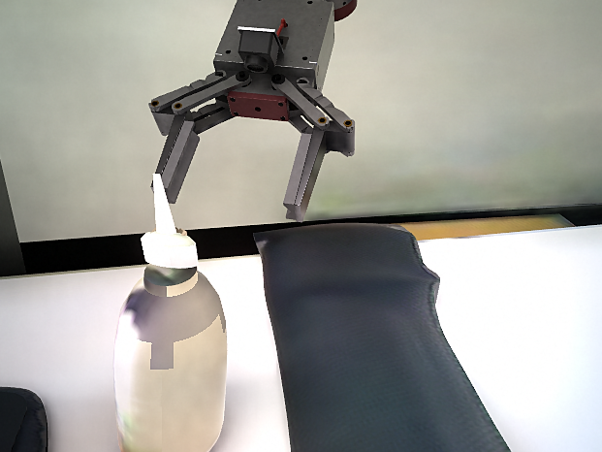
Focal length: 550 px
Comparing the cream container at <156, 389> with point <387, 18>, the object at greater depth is point <387, 18>.
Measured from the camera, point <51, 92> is 1.56 m away.
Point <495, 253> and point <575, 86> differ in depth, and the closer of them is point <495, 253>.
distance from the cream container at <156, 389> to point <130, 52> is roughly 1.46 m
